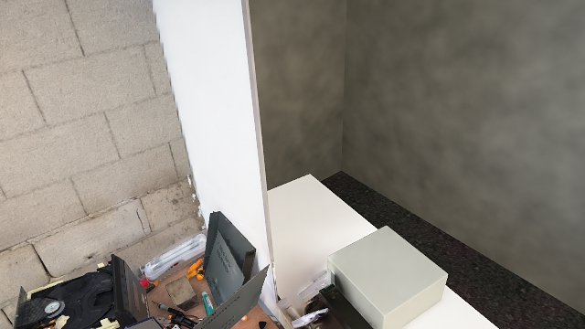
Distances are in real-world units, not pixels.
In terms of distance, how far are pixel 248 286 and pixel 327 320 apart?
16.28 inches

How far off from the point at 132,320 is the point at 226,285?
0.366m

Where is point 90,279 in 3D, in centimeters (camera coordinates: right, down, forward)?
(-70.9, 40.2, 133.3)

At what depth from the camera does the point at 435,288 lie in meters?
1.369

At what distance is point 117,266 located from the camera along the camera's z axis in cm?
134.1

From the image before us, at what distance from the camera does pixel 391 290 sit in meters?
1.330

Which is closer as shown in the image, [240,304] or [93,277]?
[240,304]

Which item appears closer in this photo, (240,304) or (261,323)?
(240,304)

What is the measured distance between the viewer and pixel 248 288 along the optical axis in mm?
1117

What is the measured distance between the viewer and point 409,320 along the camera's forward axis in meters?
1.376

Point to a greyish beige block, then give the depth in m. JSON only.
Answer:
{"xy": [187, 300], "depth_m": 1.495}

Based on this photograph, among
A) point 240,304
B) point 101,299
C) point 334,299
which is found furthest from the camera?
point 334,299

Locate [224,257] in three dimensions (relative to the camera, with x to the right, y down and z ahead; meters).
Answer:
(-0.272, 0.371, 1.522)

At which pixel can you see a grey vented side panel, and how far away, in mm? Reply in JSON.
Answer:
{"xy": [232, 313], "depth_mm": 1147}

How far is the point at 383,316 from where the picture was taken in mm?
1251

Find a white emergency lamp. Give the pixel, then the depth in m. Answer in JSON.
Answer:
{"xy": [191, 253], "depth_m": 1.725}

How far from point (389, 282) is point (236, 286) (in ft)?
1.841

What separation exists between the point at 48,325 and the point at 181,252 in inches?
22.88

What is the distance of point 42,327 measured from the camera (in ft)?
3.891

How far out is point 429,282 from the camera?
4.427 ft

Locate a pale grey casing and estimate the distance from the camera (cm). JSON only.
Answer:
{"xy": [403, 294], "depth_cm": 131.2}
